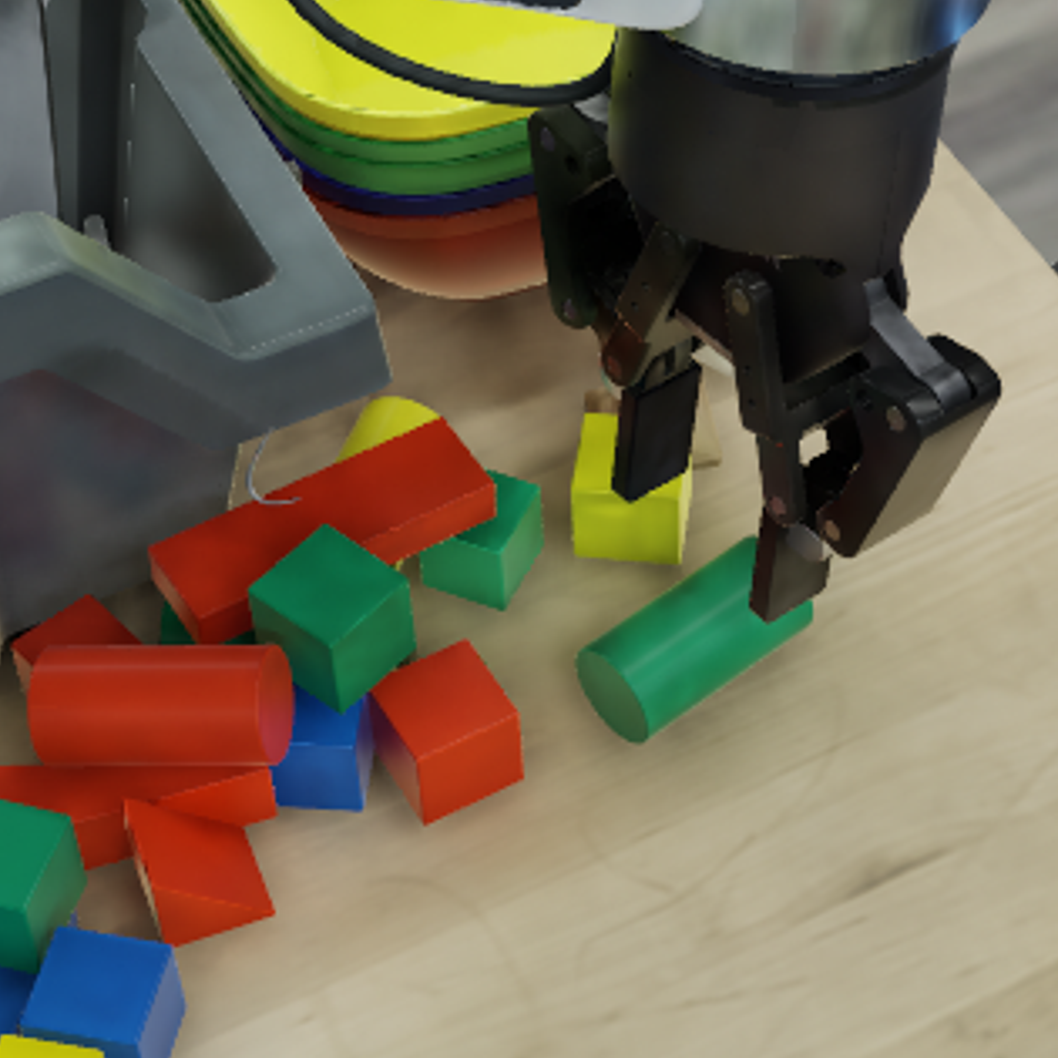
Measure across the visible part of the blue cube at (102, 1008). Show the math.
True span ≈ 3.9 cm
Edges: (33, 984), (177, 1034)
Apparent span = √((177 − 33)² + (1034 − 984)²) = 152 px
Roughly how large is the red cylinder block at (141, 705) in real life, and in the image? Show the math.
True span ≈ 6.5 cm
Edges: (27, 705), (291, 705)
Apparent span = 291 − 27 = 264 px
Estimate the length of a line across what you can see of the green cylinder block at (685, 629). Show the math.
True span ≈ 3.0 cm
Edges: (661, 595), (725, 686)
Apparent span = √((725 − 661)² + (686 − 595)²) = 111 px
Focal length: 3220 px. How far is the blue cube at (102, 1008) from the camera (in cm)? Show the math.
Distance = focal length × true span / apparent span = 3220 × 3.9 / 152 = 82.6 cm
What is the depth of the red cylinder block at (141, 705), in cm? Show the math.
Distance = focal length × true span / apparent span = 3220 × 6.5 / 264 = 79.3 cm
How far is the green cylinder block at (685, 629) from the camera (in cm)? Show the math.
Distance = focal length × true span / apparent span = 3220 × 3.0 / 111 = 87.0 cm
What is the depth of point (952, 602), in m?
0.89
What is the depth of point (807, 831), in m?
0.84
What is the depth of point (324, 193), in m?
0.87
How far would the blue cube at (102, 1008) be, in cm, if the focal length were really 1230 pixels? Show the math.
Distance = focal length × true span / apparent span = 1230 × 3.9 / 152 = 31.6 cm
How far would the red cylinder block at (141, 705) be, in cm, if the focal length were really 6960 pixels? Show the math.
Distance = focal length × true span / apparent span = 6960 × 6.5 / 264 = 171.4 cm
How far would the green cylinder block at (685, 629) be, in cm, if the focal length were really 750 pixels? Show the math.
Distance = focal length × true span / apparent span = 750 × 3.0 / 111 = 20.3 cm
